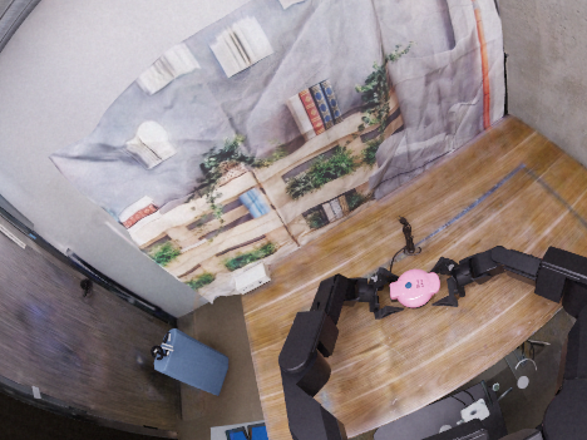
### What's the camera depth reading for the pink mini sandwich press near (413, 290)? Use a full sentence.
The image puts the pink mini sandwich press near (413, 290) at a depth of 79 centimeters.

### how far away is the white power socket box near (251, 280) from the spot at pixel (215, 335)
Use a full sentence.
A string stretched from the spot at pixel (215, 335) to the white power socket box near (251, 280) would measure 132 centimeters.

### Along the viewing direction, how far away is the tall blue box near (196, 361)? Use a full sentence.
Measured from the camera, the tall blue box near (196, 361) is 165 centimeters away.

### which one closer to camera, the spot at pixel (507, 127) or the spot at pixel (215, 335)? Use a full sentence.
In the depth comparison of the spot at pixel (507, 127) and the spot at pixel (215, 335), the closer one is the spot at pixel (507, 127).

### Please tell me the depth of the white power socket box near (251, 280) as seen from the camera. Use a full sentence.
The camera is separated from the white power socket box near (251, 280) by 112 centimeters.

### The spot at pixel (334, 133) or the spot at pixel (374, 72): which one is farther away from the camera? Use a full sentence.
Looking at the spot at pixel (334, 133) and the spot at pixel (374, 72), the one further back is the spot at pixel (334, 133).

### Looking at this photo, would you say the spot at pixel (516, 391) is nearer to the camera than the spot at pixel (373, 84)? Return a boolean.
False

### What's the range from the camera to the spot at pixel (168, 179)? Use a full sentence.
Along the camera's viewing axis, the spot at pixel (168, 179) is 80 centimeters out.

